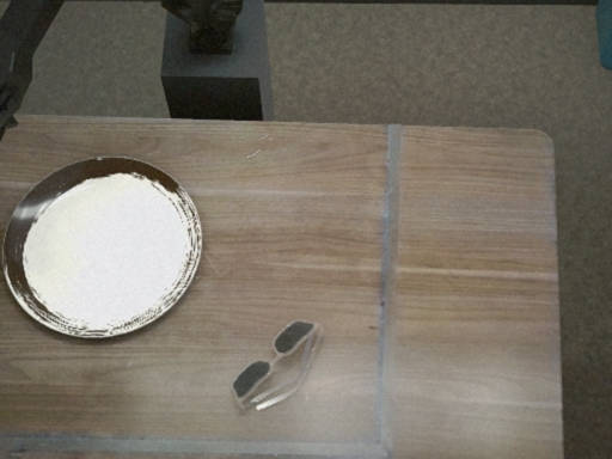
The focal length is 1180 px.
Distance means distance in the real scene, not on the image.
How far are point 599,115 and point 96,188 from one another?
4.630 ft

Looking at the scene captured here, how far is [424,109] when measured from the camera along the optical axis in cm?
265.5

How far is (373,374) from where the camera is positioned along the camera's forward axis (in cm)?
148.2

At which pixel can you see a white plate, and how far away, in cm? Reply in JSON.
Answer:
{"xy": [139, 222], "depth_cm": 157.8}

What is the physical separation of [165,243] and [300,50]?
1.257 metres

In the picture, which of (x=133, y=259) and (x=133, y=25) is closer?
(x=133, y=259)

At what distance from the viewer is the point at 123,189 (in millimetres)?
1600

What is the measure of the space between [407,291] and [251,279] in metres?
0.202

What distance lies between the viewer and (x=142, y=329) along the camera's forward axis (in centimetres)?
151.6

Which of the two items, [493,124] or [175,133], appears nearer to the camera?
[175,133]

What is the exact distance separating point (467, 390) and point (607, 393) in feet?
3.224

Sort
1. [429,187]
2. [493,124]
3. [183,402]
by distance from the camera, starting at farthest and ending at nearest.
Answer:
[493,124] → [429,187] → [183,402]

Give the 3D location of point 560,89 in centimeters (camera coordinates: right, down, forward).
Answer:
(57.3, -31.7, 267.0)

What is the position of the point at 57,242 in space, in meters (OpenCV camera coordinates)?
(-0.329, 0.017, 1.568)

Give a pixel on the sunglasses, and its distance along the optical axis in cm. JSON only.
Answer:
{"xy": [283, 348], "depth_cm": 147.3}

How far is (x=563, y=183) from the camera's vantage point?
2.566 m

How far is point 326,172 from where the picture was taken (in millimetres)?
1608

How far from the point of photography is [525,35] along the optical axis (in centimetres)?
273.5

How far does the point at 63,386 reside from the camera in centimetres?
148.5
